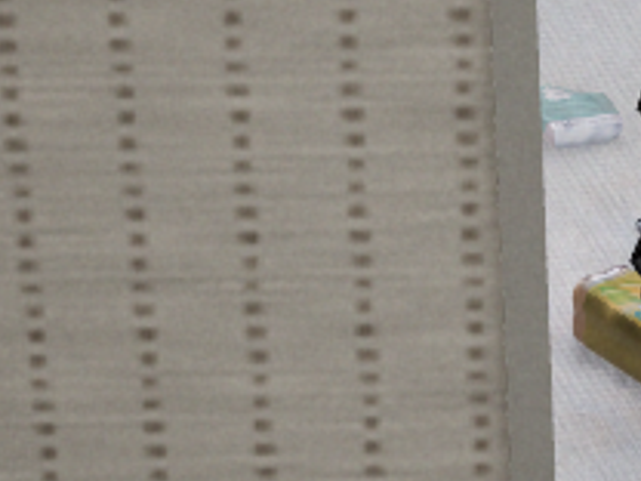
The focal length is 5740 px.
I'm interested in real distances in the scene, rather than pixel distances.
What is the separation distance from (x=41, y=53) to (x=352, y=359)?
288mm

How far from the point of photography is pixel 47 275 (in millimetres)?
3587

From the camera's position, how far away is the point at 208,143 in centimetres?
354.3

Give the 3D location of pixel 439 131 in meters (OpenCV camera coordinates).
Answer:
(0.073, -0.067, 3.539)

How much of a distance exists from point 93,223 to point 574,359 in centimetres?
88.2

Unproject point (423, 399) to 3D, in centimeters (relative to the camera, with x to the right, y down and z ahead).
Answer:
(6.5, 10.0, 363.1)

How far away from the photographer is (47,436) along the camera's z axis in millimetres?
3642

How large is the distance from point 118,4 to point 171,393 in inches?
10.81

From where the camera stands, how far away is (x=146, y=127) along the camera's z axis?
353.7cm

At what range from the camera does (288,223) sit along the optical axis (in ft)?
11.712

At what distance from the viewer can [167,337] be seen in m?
3.608

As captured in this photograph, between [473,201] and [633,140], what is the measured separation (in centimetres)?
115.7

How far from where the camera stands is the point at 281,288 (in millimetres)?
3592

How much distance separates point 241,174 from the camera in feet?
11.657

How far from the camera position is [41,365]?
3.617 m

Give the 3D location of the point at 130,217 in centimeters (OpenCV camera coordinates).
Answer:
(-11.8, -1.4, 356.7)

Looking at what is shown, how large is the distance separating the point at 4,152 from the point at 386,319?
0.867ft

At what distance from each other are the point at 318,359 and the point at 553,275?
90.1cm
